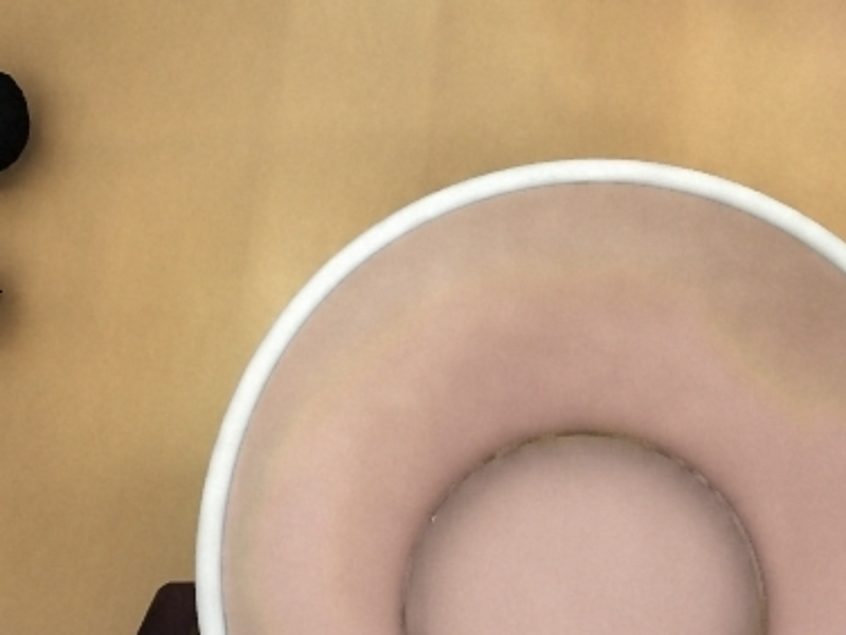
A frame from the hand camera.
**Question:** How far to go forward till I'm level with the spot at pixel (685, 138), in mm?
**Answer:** 93 mm

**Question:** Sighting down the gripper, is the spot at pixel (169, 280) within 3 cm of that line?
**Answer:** no

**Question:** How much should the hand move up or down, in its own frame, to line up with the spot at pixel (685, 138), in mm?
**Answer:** 29 mm up

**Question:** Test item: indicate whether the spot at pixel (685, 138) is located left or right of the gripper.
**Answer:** right

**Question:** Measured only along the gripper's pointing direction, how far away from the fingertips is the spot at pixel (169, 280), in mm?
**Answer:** 75 mm

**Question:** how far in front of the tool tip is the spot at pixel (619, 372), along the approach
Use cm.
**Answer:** 3.3 cm

